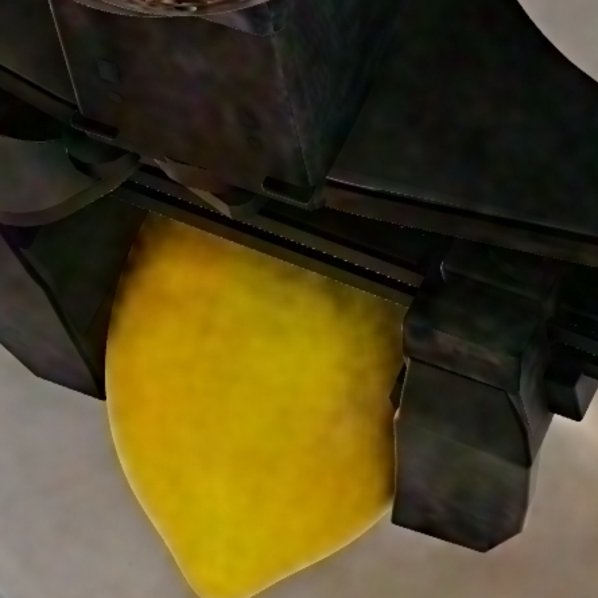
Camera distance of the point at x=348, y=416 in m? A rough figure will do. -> 0.60
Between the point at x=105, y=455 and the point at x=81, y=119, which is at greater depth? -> point at x=105, y=455
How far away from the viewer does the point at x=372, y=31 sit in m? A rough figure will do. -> 0.55
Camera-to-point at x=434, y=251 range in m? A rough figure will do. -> 0.57
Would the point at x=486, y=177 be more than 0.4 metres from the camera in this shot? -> Yes.
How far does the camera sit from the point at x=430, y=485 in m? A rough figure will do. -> 0.60
